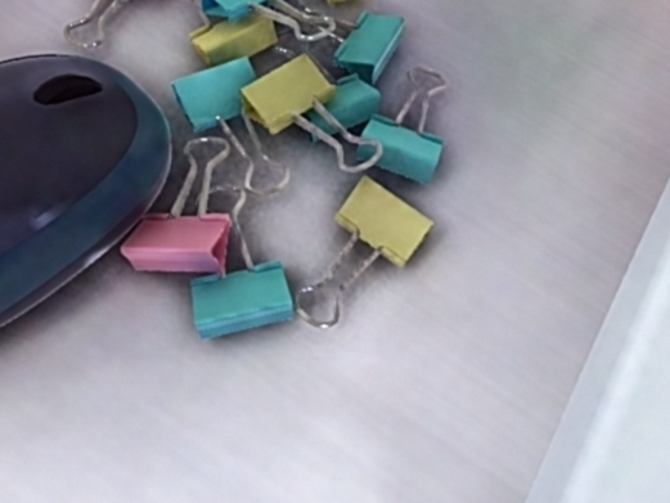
Assess if the spot at (226, 180) is at a larger distance from the camera than the spot at (629, 73). Yes or no?
=> No.
Estimate the distance from the camera to the spot at (22, 459).
=> 12.8 centimeters.
Tell me which of the spot at (648, 13) and the spot at (444, 236) is more distant from the lens.
=> The spot at (648, 13).
How far is it from the spot at (648, 13) over to the spot at (444, 236)?
=> 14.5 centimeters.
Camera distance of the spot at (234, 184)?
=> 16.2 centimeters.
Distance of the spot at (529, 311) from camera < 10 centimeters? Yes or no?
=> No.
